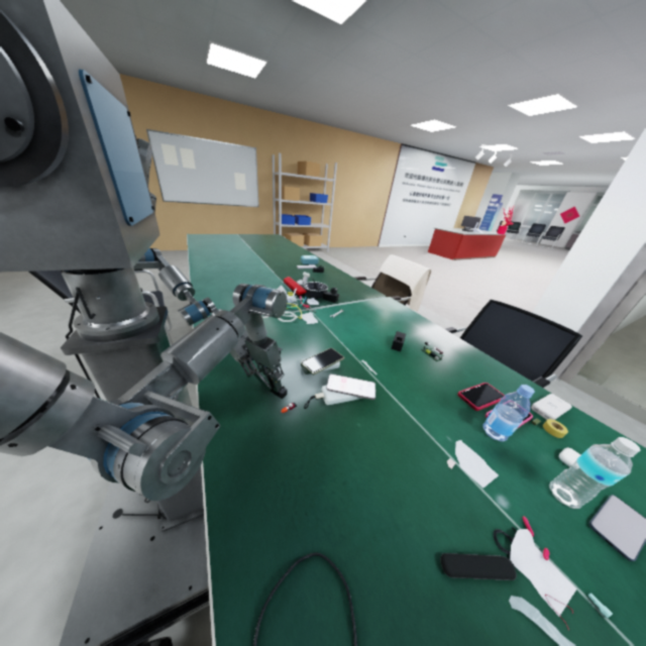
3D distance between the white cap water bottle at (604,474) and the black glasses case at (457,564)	0.373 m
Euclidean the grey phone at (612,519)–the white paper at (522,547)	0.271 m
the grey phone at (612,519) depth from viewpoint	0.535 m
